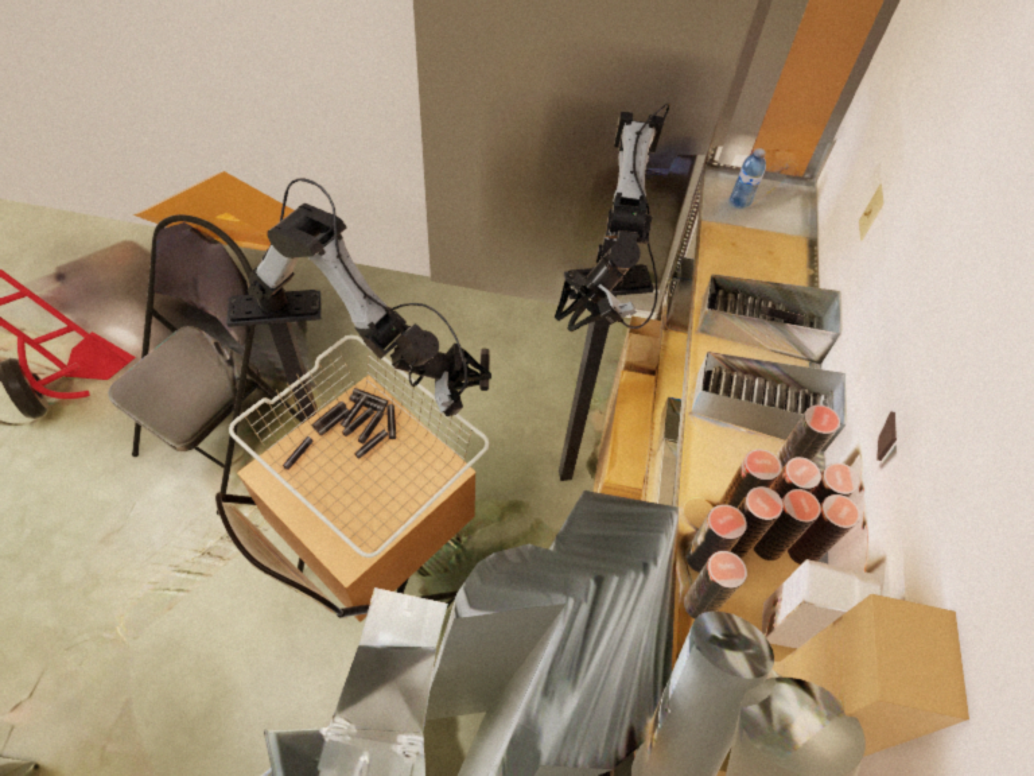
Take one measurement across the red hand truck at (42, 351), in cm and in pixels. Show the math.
True size ≈ 33.6 cm
Opposite edges: (11, 399), (66, 316)
Size in the image = √((66 − 11)² + (399 − 316)²) = 100 px
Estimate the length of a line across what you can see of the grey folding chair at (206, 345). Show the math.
True size ≈ 65.4 cm
Opposite edges: (176, 451), (235, 243)
Size in the image = √((235 − 176)² + (451 − 243)²) = 216 px
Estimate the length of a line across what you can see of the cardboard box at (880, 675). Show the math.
True size ≈ 20.7 cm
Opposite edges: (856, 604), (904, 742)
Size in the image = √((904 − 856)² + (742 − 604)²) = 146 px
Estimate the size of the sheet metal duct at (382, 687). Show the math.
True size ≈ 18.3 cm
Opposite edges: (343, 686), (429, 690)
Size in the image = √((429 − 343)² + (690 − 686)²) = 86 px
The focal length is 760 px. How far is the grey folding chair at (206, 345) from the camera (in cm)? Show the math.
Depth = focal length × true size / size in the image = 760 × 65.4 / 216 = 230.1 cm
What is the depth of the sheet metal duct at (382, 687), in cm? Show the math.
Depth = focal length × true size / size in the image = 760 × 18.3 / 86 = 161.7 cm
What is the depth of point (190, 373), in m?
2.433
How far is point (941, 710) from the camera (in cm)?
95.2
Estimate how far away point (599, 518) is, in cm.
143.4
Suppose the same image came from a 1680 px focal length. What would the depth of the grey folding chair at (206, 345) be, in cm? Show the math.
Depth = focal length × true size / size in the image = 1680 × 65.4 / 216 = 508.7 cm
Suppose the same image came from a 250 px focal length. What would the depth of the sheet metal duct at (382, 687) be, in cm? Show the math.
Depth = focal length × true size / size in the image = 250 × 18.3 / 86 = 53.2 cm
